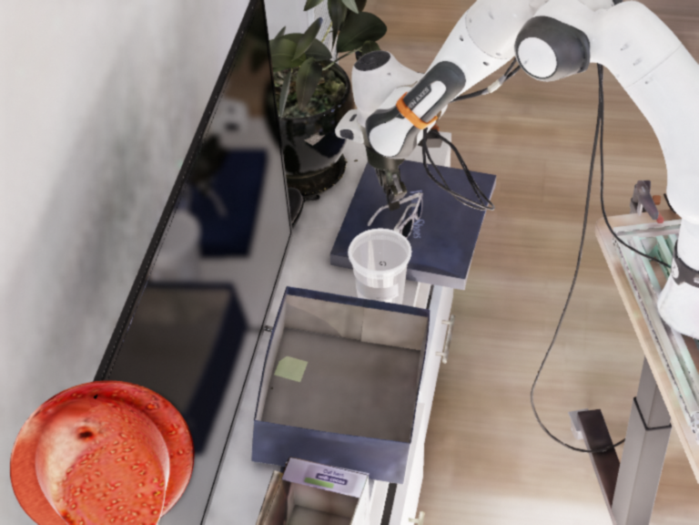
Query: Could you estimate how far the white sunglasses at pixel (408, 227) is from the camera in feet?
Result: About 8.5 feet from the camera.
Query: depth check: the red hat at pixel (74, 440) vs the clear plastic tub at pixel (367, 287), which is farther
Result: The clear plastic tub is the farther one.
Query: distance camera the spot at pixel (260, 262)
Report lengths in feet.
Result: The spot at pixel (260, 262) sits about 7.9 feet away.
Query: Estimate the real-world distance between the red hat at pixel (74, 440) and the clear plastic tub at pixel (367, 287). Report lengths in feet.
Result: Approximately 3.2 feet.
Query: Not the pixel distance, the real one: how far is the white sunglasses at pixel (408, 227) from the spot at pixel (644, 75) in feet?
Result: I get 2.3 feet.
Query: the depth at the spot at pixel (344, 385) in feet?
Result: Close to 7.9 feet.
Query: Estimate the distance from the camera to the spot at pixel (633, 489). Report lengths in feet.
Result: That's 8.6 feet.
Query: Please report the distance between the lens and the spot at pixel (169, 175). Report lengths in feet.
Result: It's 8.7 feet away.
